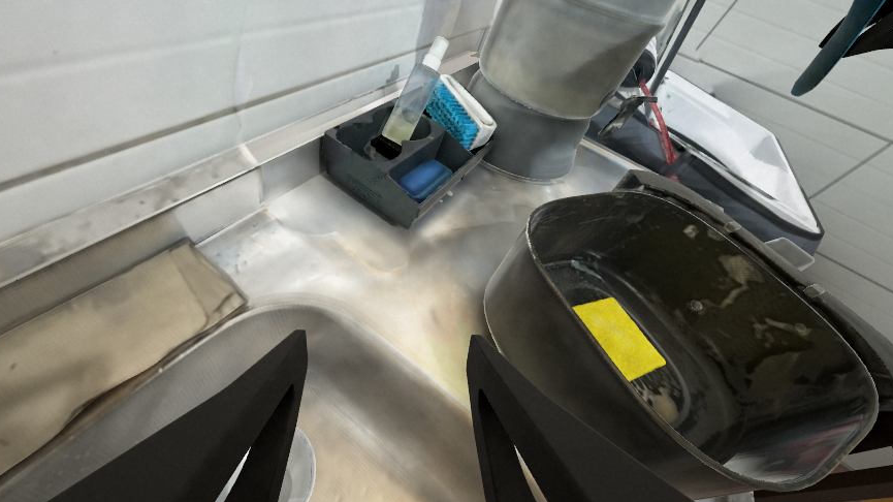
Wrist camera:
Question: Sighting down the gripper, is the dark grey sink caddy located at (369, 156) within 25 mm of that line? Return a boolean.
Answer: false

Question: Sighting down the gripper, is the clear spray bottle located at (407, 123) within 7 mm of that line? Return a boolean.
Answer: false

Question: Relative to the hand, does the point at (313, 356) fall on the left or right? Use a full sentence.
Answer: Aligning the TCP with the point at (313, 356) requires a shift to the left.

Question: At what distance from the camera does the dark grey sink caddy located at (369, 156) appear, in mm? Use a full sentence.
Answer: By my estimate, the dark grey sink caddy located at (369, 156) is 498 mm from the camera.

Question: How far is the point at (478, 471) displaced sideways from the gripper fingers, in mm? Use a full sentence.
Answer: Relative to the jaws, the side-to-side position of the point at (478, 471) is 76 mm to the right.

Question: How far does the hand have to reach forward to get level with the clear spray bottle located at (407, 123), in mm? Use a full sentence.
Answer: Looking down the gripper's axis, the fingertips are behind the clear spray bottle located at (407, 123) by 410 mm.

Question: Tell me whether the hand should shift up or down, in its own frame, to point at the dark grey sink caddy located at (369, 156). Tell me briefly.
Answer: Go down.

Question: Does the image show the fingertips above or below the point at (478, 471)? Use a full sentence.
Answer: In the image, the fingertips are above the point at (478, 471).

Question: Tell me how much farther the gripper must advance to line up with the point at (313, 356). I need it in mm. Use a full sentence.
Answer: The point at (313, 356) lies ahead of the gripper tips, along the gripper axis, by 204 mm.

